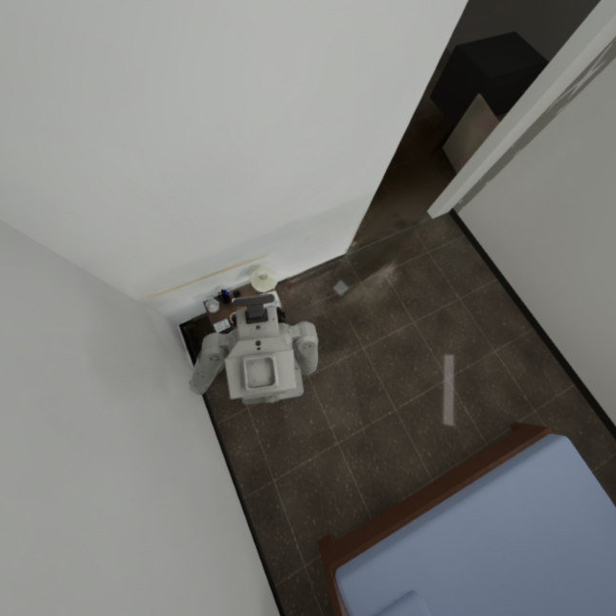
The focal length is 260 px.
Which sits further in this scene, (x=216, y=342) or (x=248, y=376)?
(x=216, y=342)

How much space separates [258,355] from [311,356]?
1.404 feet

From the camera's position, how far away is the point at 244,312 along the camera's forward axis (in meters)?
1.15

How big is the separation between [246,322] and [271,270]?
3.371 ft

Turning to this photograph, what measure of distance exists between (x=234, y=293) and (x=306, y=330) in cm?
114.3

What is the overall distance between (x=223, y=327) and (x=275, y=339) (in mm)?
1152

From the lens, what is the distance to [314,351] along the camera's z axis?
1.30 metres

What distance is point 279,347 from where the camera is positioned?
3.417 feet

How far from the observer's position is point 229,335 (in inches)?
46.22

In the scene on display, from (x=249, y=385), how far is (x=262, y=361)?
101mm

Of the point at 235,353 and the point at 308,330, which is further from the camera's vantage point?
the point at 308,330

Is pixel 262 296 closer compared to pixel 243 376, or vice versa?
pixel 243 376

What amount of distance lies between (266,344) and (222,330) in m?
1.14

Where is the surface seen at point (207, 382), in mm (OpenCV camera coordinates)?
(-525, 390, 1328)

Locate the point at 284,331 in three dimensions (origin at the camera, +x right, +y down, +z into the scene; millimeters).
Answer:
(-112, 111, 1192)

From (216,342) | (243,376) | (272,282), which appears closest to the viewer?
(243,376)

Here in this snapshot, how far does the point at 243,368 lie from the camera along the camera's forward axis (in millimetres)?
959

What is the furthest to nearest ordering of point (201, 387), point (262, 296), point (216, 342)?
1. point (201, 387)
2. point (216, 342)
3. point (262, 296)

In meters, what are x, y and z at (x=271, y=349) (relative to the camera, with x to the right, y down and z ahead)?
(-0.147, 0.166, 1.036)

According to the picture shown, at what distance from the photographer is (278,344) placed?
3.434 feet

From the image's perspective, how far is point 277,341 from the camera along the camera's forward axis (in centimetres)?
105.2

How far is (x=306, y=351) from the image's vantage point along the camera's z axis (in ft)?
4.19

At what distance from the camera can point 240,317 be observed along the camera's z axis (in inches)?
44.96
